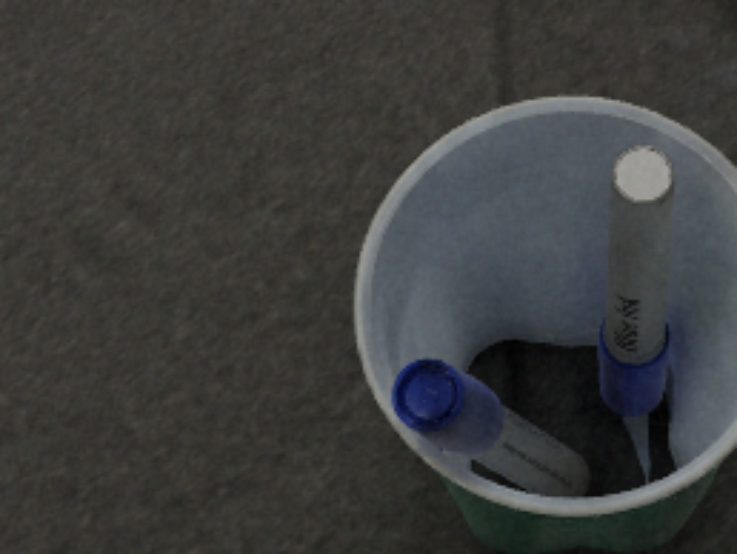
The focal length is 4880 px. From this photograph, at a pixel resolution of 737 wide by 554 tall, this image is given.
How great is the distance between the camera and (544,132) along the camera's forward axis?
111.5 centimetres

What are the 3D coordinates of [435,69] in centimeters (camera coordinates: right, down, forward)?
(1.7, -5.2, 123.7)

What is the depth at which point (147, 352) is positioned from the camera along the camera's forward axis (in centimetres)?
121.7

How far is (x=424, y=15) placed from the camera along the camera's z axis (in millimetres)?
1241

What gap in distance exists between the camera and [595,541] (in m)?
1.17

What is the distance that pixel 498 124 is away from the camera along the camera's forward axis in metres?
1.10

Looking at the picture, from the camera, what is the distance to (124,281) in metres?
1.22

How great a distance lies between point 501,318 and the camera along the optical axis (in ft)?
3.94

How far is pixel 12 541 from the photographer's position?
47.36 inches

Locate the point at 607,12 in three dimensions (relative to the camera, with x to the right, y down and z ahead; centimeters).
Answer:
(6.1, -6.7, 123.9)

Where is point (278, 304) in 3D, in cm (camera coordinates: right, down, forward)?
(-2.2, 0.7, 121.8)

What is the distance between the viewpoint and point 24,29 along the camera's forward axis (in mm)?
1244

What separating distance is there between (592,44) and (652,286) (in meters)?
0.14
